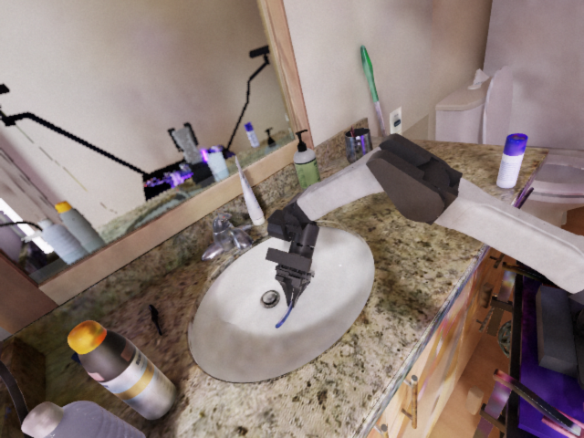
(1) Is the sun spray at column 141, row 382 or the toilet lid at column 496, row 113 the nearer one?
Solution: the sun spray
(2) the depth at the faucet at column 234, row 238?
Solution: around 0.594 m
(3) the point at column 180, row 11 or the pump bottle at column 307, row 172 nearer to camera
Solution: the point at column 180, row 11
(4) Which one is less deep in the scene, the point at column 189, row 206 or the point at column 446, row 51?
Solution: the point at column 189, row 206
(5) Work out how far the point at column 539, row 340 is from the camera's viewpoint.
Solution: around 0.426 m
(6) distance camera the point at column 187, row 180
Solution: around 0.658 m
